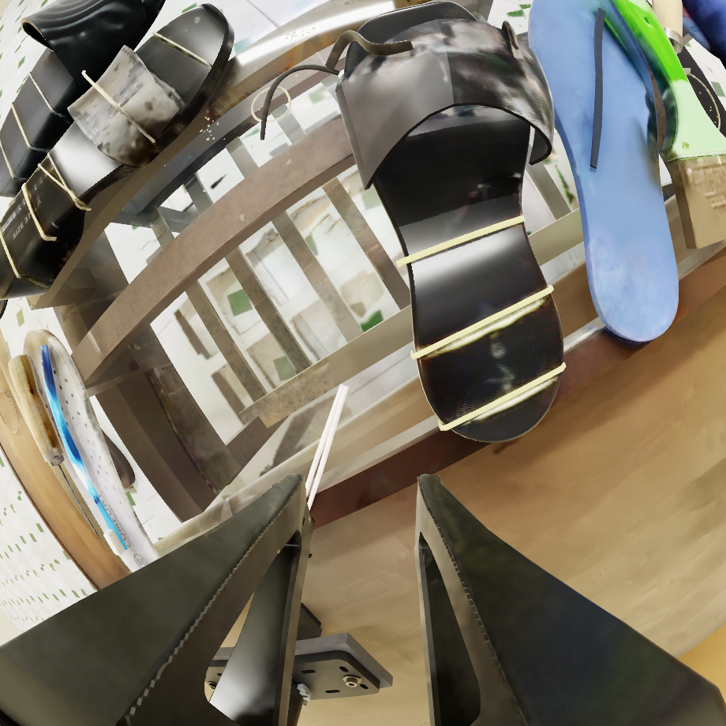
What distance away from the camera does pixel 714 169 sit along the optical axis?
0.122 metres

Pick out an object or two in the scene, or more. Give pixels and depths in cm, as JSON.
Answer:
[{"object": "blue insole", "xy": [641, 261], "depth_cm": 15.2}, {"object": "black sandal", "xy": [473, 80], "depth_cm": 10.3}, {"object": "dark thin strip", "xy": [599, 59], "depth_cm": 12.6}, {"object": "white thin strip", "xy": [331, 417], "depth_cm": 19.6}, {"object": "wooden handled awl", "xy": [48, 436], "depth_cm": 21.3}, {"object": "green paint brush", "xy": [708, 190], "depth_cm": 12.7}]

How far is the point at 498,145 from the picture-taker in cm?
14.4

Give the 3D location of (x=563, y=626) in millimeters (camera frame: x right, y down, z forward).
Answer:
(21, 27, 27)

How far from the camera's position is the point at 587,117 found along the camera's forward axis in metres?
0.139

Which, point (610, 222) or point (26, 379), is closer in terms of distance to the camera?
point (610, 222)

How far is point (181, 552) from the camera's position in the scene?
4.3 cm

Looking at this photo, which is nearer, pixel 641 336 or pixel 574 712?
pixel 574 712

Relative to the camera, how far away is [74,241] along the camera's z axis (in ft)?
0.630

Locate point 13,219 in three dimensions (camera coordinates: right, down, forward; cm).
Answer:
(-24.1, -10.0, 15.7)

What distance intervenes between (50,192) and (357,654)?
1.329ft

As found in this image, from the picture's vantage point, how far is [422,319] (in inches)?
5.56

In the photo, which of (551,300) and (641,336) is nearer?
(551,300)

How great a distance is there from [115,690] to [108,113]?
247 millimetres

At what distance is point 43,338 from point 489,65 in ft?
1.073

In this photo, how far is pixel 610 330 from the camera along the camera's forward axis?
169mm

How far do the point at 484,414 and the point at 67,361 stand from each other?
28.1 cm

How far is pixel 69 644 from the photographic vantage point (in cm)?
2.0
